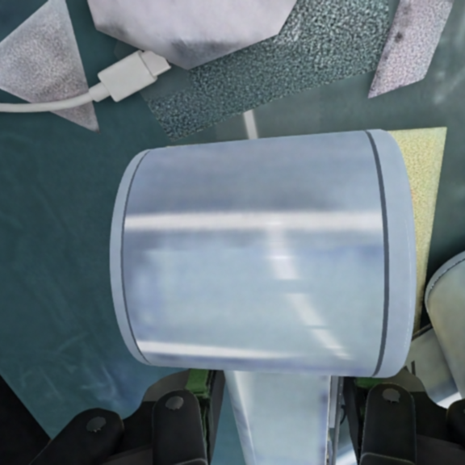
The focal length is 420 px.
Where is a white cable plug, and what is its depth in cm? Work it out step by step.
Location: (115, 85)
Endpoints: (91, 97), (162, 57)
Size in pixels = √((162 - 91)² + (97 - 57)²) = 81 px
Actual size ≈ 2.9 cm
Depth = focal length · actual size / size in pixels = 420 · 2.9 / 81 = 15.0 cm
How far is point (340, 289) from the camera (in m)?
0.078
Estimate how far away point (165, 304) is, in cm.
8.3
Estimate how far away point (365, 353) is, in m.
0.084
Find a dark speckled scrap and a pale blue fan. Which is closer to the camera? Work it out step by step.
Dark speckled scrap: at (198, 102), depth ≈ 15.4 cm
Pale blue fan: at (249, 254), depth ≈ 8.0 cm
Depths: 8.0 < 15.4
Closer to the camera: pale blue fan
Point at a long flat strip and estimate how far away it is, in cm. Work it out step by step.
Location: (406, 67)
Endpoints: (386, 40), (432, 56)
Size in pixels = √((432 - 386)² + (56 - 40)²) = 49 px
Actual size ≈ 1.7 cm
Depth = focal length · actual size / size in pixels = 420 · 1.7 / 49 = 14.6 cm
